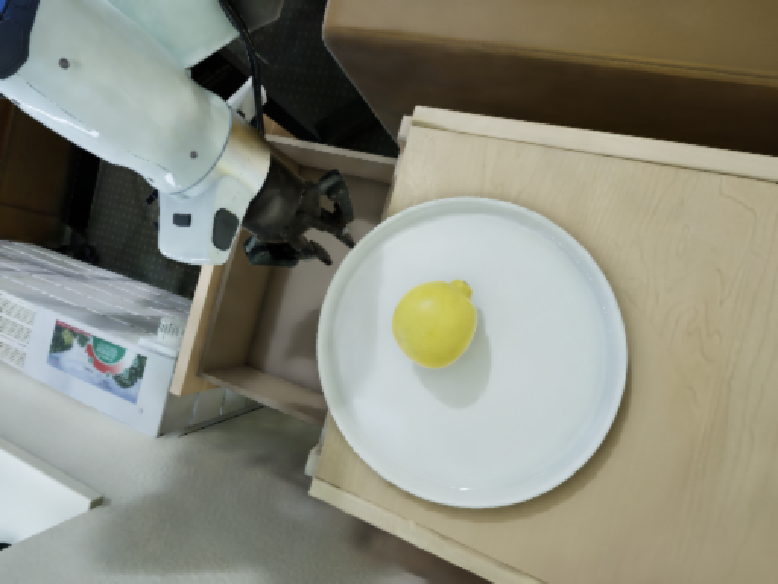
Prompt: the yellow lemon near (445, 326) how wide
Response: The real width of the yellow lemon near (445, 326) is roughly 6.8 centimeters.

